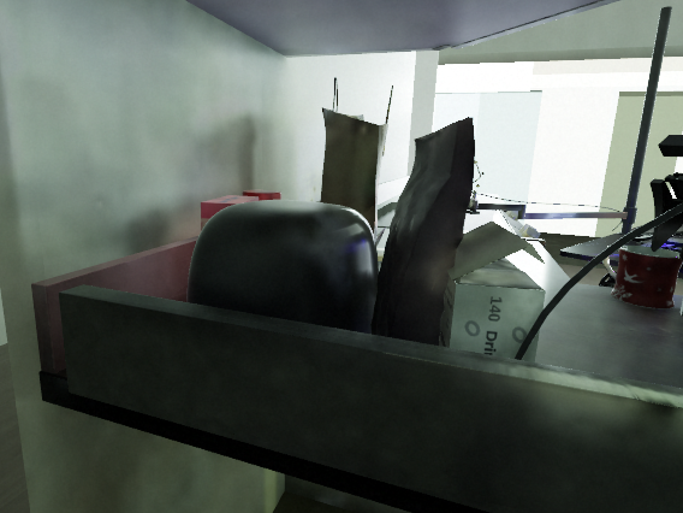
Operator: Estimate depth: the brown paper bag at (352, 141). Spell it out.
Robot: Eight hundred thirty-five millimetres.
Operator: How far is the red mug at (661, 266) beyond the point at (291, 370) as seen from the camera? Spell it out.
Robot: Three hundred ninety-one millimetres.
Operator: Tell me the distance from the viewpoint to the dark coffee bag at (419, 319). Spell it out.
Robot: Three hundred ninety-four millimetres.
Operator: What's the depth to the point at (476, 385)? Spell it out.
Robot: Two hundred ninety-seven millimetres.
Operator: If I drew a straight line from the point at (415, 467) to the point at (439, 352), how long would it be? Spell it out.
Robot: Ninety-one millimetres.
